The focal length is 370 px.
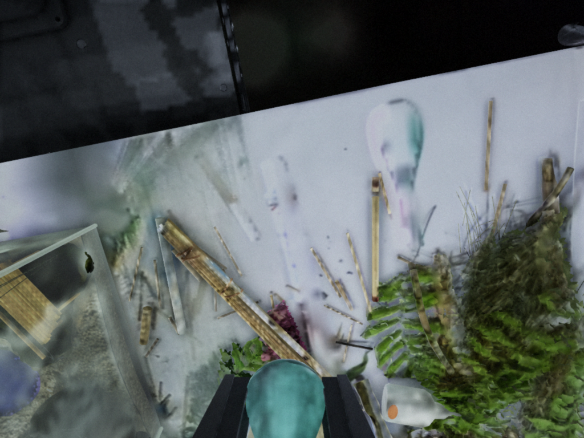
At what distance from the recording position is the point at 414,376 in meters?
0.382

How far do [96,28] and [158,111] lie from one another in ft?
0.419

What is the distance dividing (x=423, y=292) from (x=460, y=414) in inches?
5.02

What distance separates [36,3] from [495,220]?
0.581 meters

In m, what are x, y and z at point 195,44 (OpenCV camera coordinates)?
(-0.128, -0.232, 0.490)

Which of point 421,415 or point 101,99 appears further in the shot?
point 101,99

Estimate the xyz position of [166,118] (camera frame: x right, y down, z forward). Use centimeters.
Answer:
(-17.6, -14.0, 51.5)

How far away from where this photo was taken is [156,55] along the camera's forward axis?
0.494 metres

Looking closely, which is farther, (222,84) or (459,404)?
(222,84)

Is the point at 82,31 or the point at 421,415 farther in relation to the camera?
the point at 82,31

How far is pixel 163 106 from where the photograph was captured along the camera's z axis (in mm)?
511

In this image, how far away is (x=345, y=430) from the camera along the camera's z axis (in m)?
0.140

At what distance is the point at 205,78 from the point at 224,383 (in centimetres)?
43.3

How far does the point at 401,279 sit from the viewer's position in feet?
1.172

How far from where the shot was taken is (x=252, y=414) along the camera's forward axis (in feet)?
0.587

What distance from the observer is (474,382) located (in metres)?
0.360

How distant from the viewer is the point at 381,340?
373 millimetres
